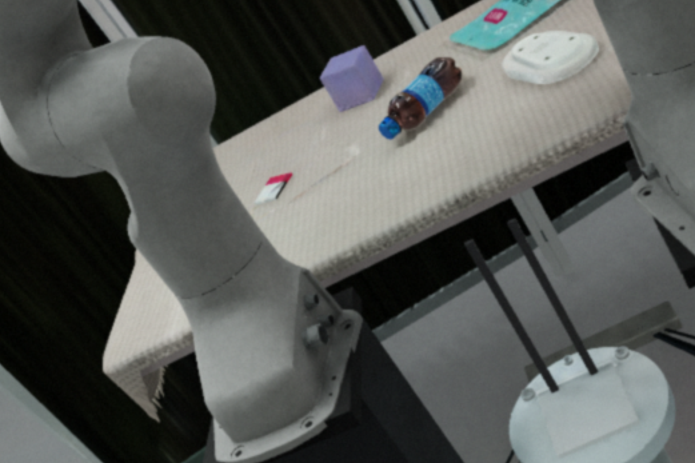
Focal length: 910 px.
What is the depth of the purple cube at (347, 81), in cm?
157.2
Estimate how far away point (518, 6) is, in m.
1.443
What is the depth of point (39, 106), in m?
0.816
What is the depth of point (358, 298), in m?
1.040
